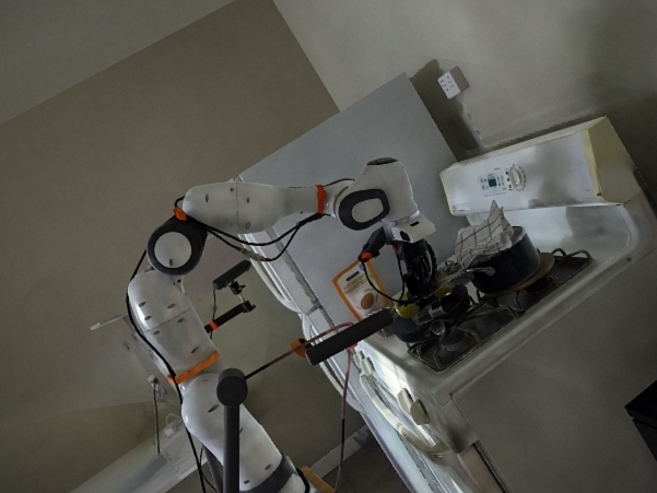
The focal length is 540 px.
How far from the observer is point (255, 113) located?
115.28 inches

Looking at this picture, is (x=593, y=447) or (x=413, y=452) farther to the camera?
(x=413, y=452)

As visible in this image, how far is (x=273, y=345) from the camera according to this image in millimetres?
2935

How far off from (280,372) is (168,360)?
6.267ft

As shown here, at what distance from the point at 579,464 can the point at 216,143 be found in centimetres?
230.2

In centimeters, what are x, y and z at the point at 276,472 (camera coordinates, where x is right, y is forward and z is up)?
(-10.9, 112.7, -46.8)

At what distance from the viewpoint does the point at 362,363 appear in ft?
5.243

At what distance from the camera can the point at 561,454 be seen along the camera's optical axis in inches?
43.88

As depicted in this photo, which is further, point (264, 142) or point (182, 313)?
point (264, 142)

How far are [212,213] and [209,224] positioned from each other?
2.4cm

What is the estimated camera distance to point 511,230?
1193 mm

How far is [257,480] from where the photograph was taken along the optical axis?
111.5 centimetres

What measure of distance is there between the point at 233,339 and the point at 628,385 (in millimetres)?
2089

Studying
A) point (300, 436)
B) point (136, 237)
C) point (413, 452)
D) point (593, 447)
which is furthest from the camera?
point (300, 436)

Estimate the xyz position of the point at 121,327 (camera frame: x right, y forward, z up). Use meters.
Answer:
(-1.047, 2.753, -0.409)

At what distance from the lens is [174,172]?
2.824 m

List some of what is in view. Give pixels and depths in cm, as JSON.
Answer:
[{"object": "white checkered towel", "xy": [467, 242], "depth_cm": 126.3}, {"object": "brown round trivet", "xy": [546, 257], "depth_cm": 127.2}, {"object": "grate", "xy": [455, 361], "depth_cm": 115.0}, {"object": "black pot", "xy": [507, 263], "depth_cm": 119.7}]

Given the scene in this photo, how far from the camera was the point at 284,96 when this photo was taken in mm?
2968
